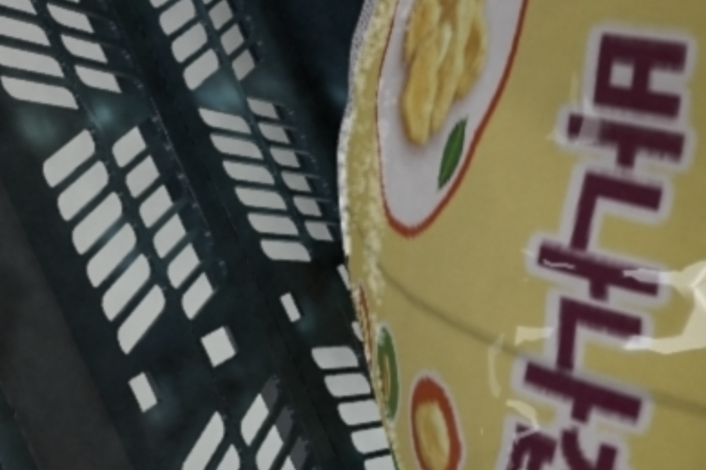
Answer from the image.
Operator: Is the dark blue crate at [2, 287] sitting left or right of the fingertips? Answer in a sentence.
Robot: Horizontally, the dark blue crate at [2, 287] is offset from the gripper to the left.
Operator: Which way must you shift to be aligned with point [202, 298]: left or right? Answer in a sentence.
Robot: In this image, point [202, 298] sits on the gripper's left.
Operator: How far must you still advance to be level with the dark blue crate at [2, 287]? Answer in a sentence.
Robot: Measured along the approach axis, the fingertips are short of the dark blue crate at [2, 287] by 8.9 cm.
Operator: How far past the fingertips, in the pointing direction, is point [202, 298]? Answer in a sentence.
Robot: Looking down the gripper's axis, the fingertips are behind point [202, 298] by 21.3 cm.
